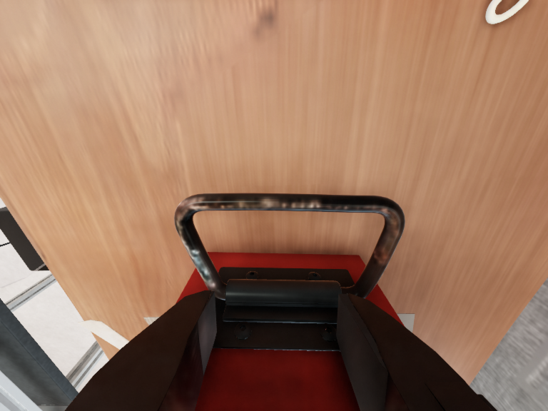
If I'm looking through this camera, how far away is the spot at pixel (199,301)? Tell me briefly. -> It's about 6.9 centimetres away.
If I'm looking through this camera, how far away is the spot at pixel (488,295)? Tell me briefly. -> It's about 15.5 centimetres away.
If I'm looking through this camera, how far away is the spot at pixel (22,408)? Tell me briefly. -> It's about 21.3 centimetres away.
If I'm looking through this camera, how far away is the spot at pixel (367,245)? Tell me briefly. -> It's about 13.7 centimetres away.
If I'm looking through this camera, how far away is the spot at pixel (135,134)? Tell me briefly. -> It's about 10.8 centimetres away.
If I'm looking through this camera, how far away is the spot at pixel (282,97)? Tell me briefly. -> It's about 10.0 centimetres away.
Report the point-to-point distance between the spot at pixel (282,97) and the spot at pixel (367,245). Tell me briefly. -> Estimated: 11.7 centimetres.
